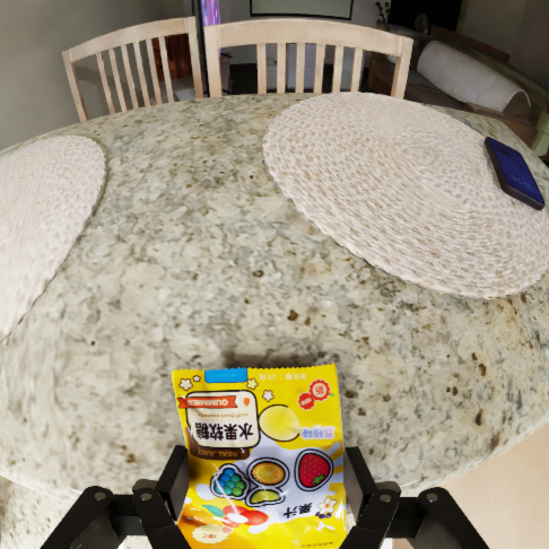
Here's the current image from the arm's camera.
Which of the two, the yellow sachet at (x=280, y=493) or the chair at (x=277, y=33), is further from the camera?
The chair.
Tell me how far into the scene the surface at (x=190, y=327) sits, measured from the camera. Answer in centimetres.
~17.5 centimeters.
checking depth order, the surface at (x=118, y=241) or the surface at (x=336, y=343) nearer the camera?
The surface at (x=336, y=343).
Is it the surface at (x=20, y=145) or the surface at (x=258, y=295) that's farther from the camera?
The surface at (x=20, y=145).
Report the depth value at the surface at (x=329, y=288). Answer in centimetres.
~19.3 centimeters.
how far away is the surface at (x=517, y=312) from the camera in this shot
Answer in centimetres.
~17.9 centimeters.
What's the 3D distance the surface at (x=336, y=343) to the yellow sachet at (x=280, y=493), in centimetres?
~9.4 centimeters.
